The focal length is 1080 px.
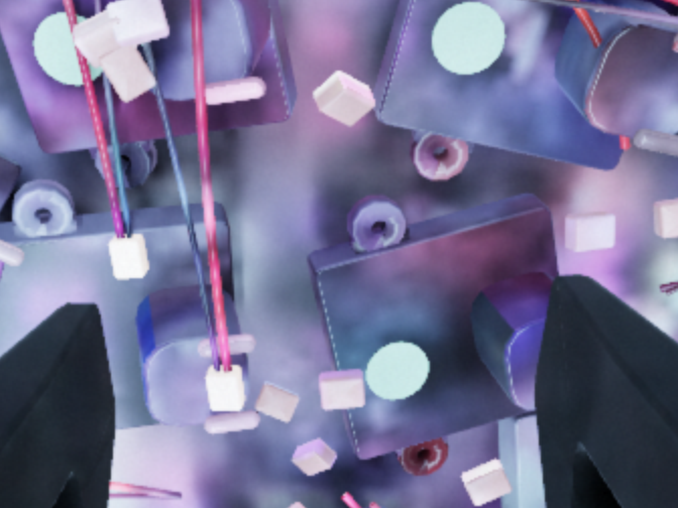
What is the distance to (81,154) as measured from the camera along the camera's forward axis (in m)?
0.166

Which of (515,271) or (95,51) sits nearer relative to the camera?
(95,51)

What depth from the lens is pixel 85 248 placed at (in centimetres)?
15.2

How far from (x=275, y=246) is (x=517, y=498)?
5.8 cm

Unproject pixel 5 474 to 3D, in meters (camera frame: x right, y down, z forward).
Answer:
(-0.021, 0.014, 0.066)

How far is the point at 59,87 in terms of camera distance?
0.484 ft

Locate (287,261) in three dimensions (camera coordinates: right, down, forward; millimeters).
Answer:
(-8, 1, 176)

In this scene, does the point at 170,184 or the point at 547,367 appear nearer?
the point at 547,367

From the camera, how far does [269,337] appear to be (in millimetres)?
184

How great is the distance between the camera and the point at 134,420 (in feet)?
0.550

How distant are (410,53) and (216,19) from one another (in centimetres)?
3.3

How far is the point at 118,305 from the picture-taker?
6.20 inches

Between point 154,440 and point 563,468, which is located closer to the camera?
point 563,468

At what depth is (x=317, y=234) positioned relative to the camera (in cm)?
17.4

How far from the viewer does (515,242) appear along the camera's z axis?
0.162 m

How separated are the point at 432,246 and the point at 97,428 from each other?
78mm

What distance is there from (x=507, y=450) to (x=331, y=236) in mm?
46
